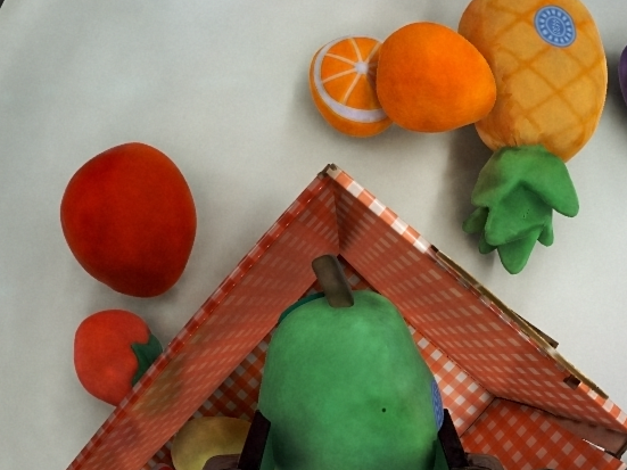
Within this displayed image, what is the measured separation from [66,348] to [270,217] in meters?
0.173

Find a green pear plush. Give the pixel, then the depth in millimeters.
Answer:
(352, 420), 132 millimeters

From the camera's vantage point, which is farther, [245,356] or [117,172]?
[245,356]

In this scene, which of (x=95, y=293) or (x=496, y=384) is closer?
(x=496, y=384)

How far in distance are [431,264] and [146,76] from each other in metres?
0.226

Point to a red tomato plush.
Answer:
[118, 233]

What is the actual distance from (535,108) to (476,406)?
168mm

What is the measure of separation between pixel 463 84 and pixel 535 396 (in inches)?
5.99

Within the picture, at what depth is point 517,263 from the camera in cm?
21.4

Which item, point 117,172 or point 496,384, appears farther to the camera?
point 496,384

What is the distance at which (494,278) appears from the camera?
0.243 metres

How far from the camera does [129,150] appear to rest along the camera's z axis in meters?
0.205

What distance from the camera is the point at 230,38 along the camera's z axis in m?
0.263

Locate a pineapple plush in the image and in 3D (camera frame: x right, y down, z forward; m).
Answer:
(539, 49), at (0.103, -0.085, 0.170)

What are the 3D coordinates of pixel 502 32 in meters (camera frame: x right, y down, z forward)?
(0.087, -0.095, 0.177)

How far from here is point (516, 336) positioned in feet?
0.486

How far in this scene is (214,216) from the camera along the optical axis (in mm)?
260

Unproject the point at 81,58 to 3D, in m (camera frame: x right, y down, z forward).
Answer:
(-0.172, -0.127, 0.274)

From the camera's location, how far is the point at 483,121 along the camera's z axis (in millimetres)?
202

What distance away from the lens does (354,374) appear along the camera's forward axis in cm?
13.4
